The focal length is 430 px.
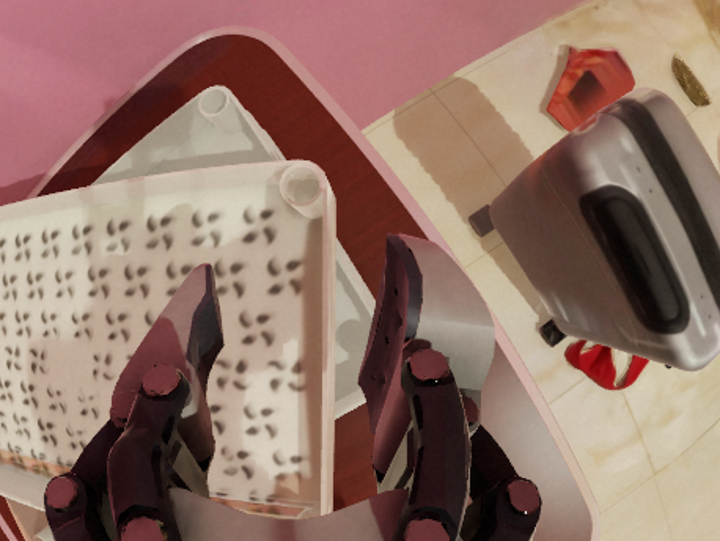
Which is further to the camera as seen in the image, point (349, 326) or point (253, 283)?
point (349, 326)

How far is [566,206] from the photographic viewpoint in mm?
504

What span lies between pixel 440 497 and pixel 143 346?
74mm

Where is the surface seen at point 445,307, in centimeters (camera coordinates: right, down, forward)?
(1.7, 0.7, 8.4)

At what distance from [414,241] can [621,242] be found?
44.0 centimetres

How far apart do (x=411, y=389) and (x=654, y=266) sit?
460 millimetres

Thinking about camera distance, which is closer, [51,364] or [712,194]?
[51,364]

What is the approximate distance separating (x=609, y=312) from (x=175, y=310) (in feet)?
2.00

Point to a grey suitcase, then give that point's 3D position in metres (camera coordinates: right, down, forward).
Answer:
(631, 271), at (0.320, -0.010, 0.437)

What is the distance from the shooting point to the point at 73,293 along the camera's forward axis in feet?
0.67

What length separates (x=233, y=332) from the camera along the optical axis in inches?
7.69

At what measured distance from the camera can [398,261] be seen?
9.4cm

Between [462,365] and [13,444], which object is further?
[13,444]

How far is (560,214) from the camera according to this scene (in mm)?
533

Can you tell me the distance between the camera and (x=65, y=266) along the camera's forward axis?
0.671ft

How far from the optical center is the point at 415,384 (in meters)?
0.08

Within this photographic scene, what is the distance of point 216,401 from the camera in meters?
0.20

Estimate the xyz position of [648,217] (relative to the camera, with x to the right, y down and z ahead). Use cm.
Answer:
(31.5, -6.8, 39.6)
